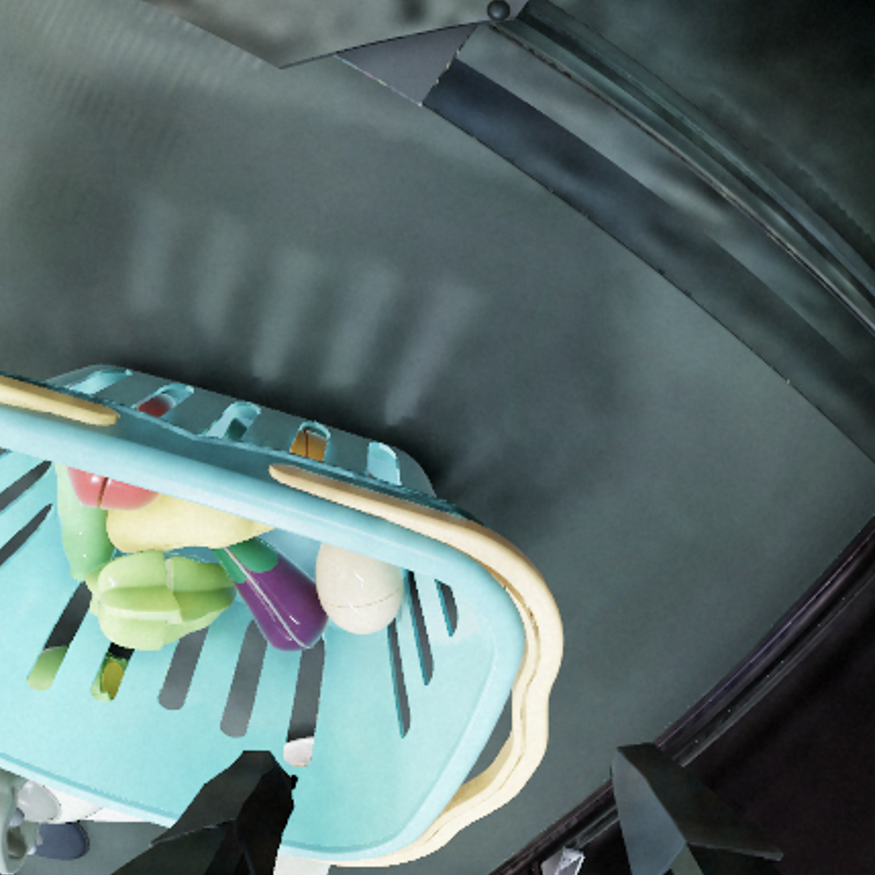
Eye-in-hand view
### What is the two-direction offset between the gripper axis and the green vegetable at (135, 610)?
Left by 13.9 centimeters / down by 5.2 centimeters.

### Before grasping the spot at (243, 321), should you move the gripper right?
No.

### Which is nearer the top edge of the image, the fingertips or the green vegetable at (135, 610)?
The green vegetable at (135, 610).

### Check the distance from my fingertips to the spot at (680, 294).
23.5 centimeters.

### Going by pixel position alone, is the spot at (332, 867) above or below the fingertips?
Below.

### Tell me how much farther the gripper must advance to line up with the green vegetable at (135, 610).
14.4 centimeters.

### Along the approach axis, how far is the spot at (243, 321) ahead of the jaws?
19.4 centimeters.

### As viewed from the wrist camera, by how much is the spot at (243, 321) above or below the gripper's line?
Up by 6.7 centimeters.

